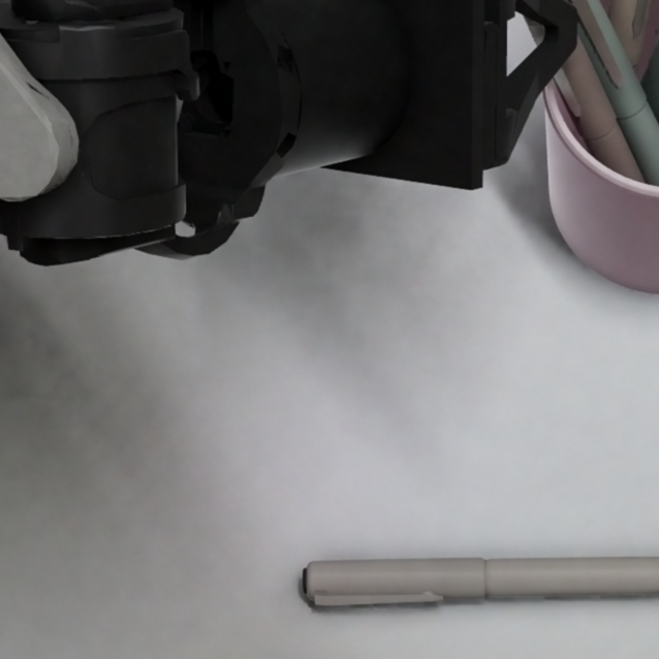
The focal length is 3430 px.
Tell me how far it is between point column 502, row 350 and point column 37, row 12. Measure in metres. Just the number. 0.33
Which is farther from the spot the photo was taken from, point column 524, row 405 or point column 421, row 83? point column 524, row 405
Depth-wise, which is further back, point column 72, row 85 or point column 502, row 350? point column 502, row 350
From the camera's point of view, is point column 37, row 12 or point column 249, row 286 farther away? point column 249, row 286
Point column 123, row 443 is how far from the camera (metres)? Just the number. 1.22
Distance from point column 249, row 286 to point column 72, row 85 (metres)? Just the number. 0.31
